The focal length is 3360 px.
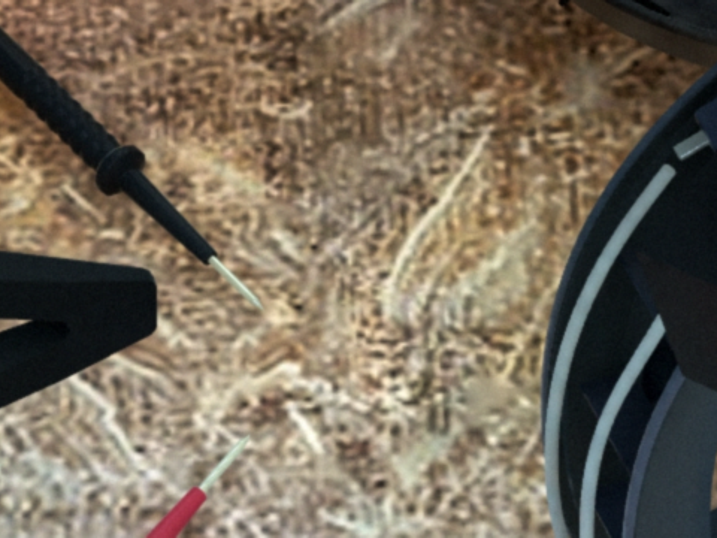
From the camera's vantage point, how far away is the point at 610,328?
535 mm

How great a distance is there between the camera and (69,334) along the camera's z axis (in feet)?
1.76

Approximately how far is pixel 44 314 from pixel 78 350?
1.3 centimetres

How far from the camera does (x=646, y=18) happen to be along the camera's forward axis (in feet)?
2.31

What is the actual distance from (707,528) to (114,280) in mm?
105

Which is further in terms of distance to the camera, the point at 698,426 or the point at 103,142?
the point at 103,142

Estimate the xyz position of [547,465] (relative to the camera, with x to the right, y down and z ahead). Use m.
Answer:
(0.031, 0.032, 0.551)

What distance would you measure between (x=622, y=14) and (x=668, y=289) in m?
0.37

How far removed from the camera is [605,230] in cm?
51.8

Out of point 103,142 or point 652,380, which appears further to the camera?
point 103,142

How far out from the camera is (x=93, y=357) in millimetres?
545

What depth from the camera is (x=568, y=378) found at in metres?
0.54

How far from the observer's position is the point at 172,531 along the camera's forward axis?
64.3 centimetres

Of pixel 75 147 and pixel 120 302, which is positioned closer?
pixel 120 302

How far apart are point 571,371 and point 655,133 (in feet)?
0.17

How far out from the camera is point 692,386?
1.646 ft

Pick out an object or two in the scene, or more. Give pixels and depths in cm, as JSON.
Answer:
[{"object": "red multimeter probe", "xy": [169, 529], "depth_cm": 64.2}, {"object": "black multimeter probe", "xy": [115, 159], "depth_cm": 69.3}]

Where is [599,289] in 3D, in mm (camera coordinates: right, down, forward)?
(38, 3, 525)
